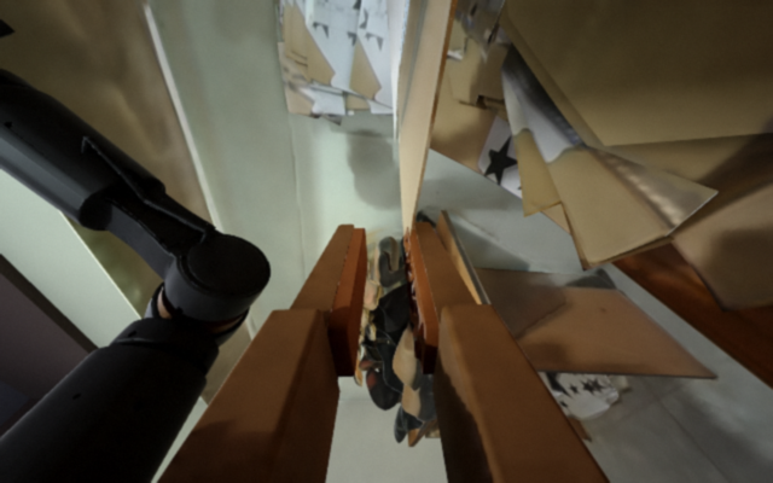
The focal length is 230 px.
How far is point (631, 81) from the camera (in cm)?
8.1
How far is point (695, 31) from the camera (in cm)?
6.4
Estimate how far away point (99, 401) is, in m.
0.160
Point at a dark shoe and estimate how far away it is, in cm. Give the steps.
Position in the image: (390, 396)
Edges: (366, 377), (394, 406)
Size in pixels = √((394 − 366)² + (406 − 377)²) = 40 px
Physical size ≈ 13.3 cm
Depth = focal length × physical size ÷ size in pixels = 230 × 13.3 ÷ 40 = 76.5 cm
